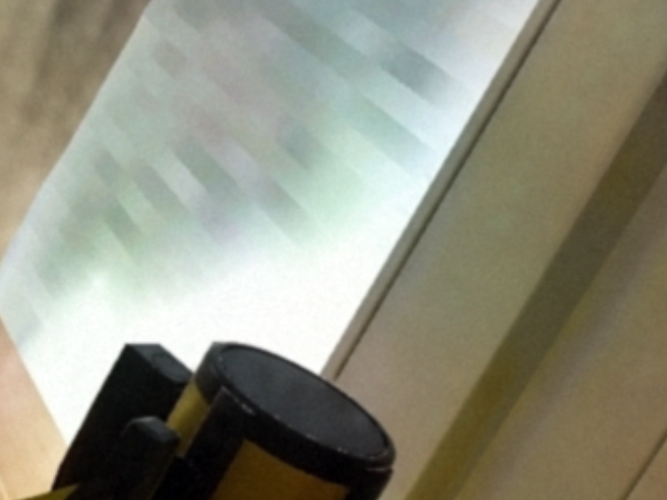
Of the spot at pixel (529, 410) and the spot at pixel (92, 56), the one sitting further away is the spot at pixel (92, 56).
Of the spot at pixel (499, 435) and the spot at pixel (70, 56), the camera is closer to the spot at pixel (499, 435).
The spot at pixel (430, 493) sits 79.4 cm from the camera.
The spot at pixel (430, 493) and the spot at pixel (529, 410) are 6.6 cm apart.
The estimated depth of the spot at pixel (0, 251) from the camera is 124.4 cm.
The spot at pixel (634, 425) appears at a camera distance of 71.7 cm.
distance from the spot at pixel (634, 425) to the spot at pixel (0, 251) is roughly 66.0 cm
